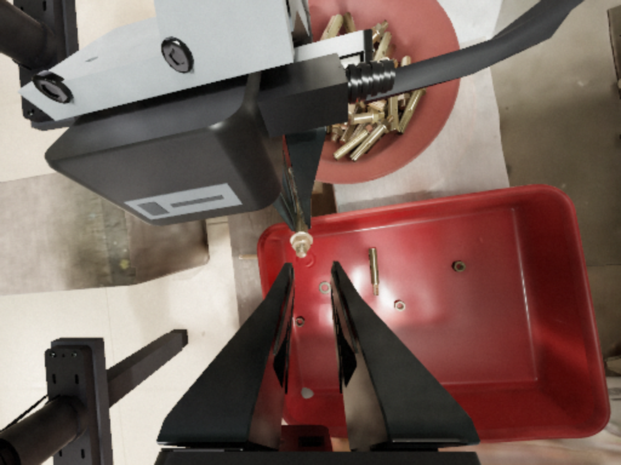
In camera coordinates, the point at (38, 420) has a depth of 9.7 in.
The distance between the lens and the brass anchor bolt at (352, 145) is 8.9 in.
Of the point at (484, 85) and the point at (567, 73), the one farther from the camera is the point at (567, 73).
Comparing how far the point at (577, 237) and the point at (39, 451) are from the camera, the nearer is the point at (577, 237).
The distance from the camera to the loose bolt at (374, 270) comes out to 9.3 in.
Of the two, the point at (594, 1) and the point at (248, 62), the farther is the point at (594, 1).
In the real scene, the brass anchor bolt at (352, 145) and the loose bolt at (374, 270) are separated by 6.0 in, point to point.
